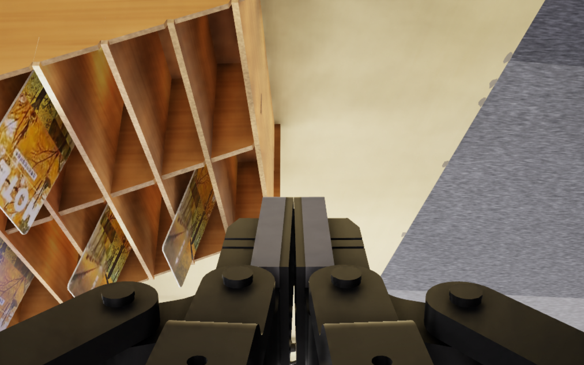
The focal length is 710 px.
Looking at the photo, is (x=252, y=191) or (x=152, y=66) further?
(x=252, y=191)

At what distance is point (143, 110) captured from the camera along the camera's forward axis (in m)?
0.313

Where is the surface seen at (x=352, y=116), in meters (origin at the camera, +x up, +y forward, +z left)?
(0.044, 0.472, -0.040)

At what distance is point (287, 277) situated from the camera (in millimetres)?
123

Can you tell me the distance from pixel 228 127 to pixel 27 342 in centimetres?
26.5

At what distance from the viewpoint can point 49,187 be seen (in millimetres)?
321

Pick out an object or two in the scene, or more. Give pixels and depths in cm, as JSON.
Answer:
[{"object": "card", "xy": [182, 224], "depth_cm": 38.6}]

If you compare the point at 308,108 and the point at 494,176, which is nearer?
the point at 308,108

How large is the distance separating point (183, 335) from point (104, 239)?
0.313 meters

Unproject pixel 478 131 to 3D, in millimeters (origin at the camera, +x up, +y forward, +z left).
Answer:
(126, 1773, -465)

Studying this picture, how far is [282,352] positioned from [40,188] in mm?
217

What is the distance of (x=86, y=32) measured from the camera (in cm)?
26.6

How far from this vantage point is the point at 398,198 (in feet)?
1.864

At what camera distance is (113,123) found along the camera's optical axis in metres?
0.351

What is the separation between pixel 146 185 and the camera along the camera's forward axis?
13.65 inches

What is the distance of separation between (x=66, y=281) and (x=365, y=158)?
0.734 ft

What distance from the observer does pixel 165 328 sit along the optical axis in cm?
9.3

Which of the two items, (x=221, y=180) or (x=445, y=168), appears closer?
(x=221, y=180)
